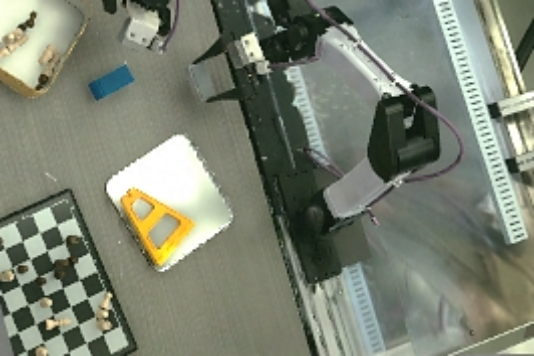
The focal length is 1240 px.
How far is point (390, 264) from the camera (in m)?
2.25
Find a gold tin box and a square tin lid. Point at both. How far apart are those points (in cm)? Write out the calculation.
Gold tin box: pixel (49, 1), depth ~ 210.4 cm
Square tin lid: pixel (179, 188), depth ~ 212.2 cm
Offset across the image ~ 38.9 cm
Depth offset = 212.2 - 210.4 = 1.8 cm
Distance = sqrt(offset across the image**2 + depth offset**2) = sqrt(38.9**2 + 1.8**2) = 38.9 cm
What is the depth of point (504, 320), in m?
2.31
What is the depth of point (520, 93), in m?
2.46
